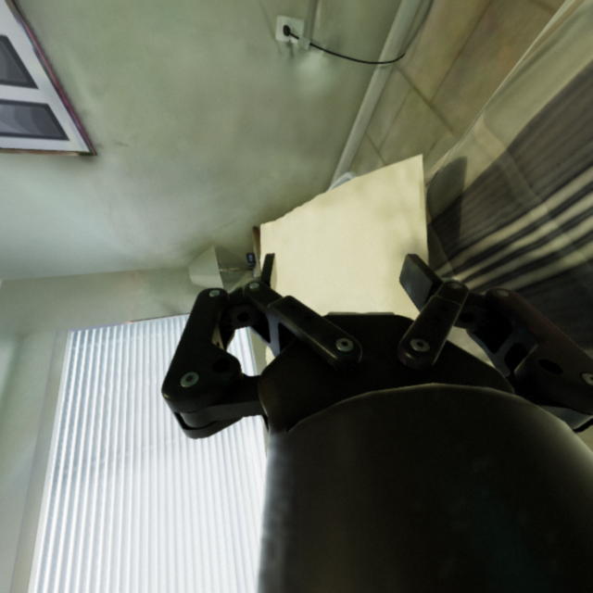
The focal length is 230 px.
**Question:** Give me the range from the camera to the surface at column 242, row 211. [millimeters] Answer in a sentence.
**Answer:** Relative to the camera, the surface at column 242, row 211 sits at a depth of 1703 mm.

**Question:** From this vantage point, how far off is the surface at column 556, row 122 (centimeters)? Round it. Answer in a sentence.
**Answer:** The surface at column 556, row 122 lies at roughly 15 cm from the camera.

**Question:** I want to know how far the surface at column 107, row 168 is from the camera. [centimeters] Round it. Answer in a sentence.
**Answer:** The range from the camera to the surface at column 107, row 168 is 122 cm.

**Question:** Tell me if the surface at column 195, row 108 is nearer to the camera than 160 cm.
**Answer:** yes

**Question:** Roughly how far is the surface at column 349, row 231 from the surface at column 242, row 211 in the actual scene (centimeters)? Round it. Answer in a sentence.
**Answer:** The surface at column 242, row 211 lies at a distance from the surface at column 349, row 231 of about 160 cm.

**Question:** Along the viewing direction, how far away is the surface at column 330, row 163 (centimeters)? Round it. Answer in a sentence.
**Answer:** The camera sees the surface at column 330, row 163 at a depth of 153 cm.

